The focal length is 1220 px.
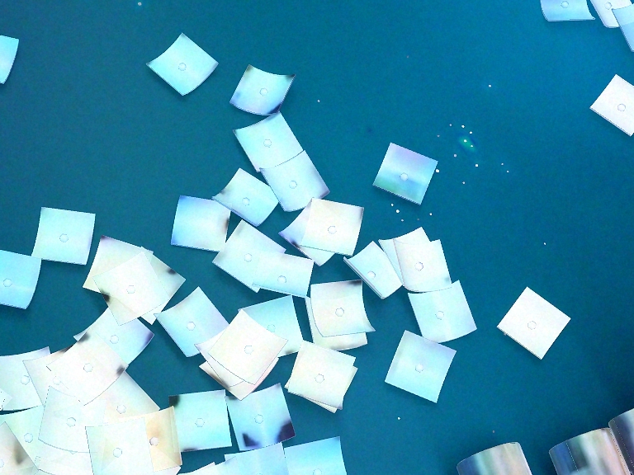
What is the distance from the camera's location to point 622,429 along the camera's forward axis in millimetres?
304

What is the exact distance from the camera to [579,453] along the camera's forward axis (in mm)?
296

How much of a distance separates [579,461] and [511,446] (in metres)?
0.017

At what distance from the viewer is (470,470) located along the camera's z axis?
11.58 inches

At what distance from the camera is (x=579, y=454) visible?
0.296 metres

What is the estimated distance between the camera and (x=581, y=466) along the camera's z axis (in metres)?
0.295

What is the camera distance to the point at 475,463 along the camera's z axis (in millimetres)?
293

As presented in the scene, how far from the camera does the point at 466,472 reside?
0.969 ft

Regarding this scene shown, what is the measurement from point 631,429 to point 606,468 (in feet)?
0.046

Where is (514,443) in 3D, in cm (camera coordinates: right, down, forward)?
(4.8, 5.0, 29.6)

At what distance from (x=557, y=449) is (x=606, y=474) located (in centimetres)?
1.3

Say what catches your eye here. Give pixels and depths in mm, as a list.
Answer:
- pale curved square (290, 188): 332 mm
- off-white curved square (326, 232): 325 mm

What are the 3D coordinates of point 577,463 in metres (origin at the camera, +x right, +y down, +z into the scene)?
(0.063, 0.055, 0.296)

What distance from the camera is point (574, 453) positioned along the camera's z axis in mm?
297

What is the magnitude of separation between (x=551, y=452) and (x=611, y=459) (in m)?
0.015
